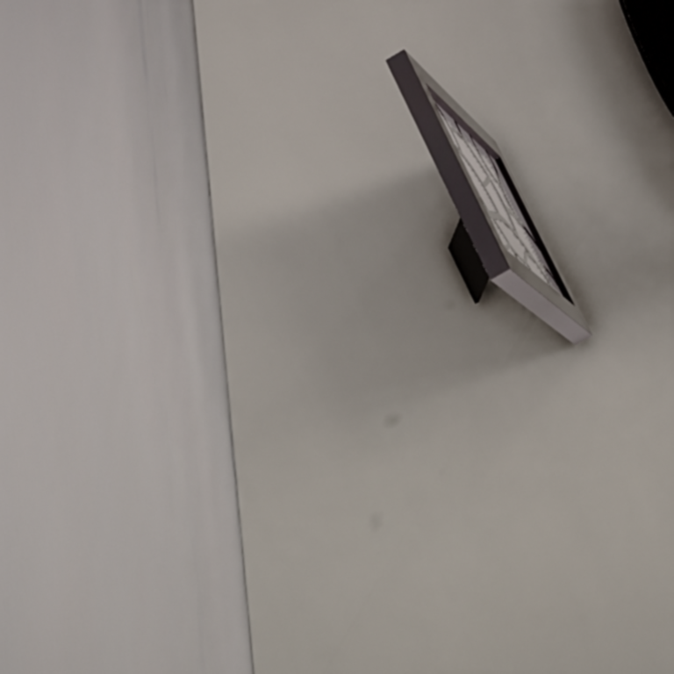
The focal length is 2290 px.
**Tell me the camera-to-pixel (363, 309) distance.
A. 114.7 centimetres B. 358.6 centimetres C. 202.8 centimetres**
A

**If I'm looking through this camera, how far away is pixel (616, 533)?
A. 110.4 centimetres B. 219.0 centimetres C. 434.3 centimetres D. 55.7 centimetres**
A

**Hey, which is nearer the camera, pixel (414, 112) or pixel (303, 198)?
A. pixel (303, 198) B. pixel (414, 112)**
B

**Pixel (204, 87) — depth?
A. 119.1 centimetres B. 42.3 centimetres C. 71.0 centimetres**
A

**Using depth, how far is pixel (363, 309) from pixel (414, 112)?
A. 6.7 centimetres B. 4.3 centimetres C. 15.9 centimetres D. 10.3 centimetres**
C

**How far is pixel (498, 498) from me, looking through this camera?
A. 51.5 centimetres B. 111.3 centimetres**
B

